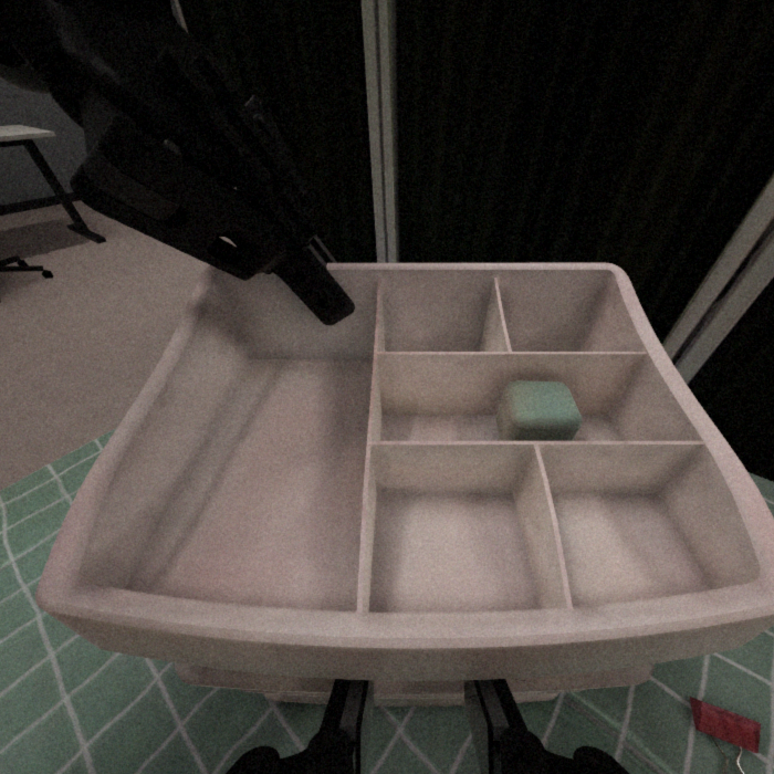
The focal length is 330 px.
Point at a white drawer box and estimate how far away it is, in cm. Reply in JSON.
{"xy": [409, 556], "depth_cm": 12.0}
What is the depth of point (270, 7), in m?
0.493
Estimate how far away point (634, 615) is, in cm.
8.9
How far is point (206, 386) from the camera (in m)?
0.158
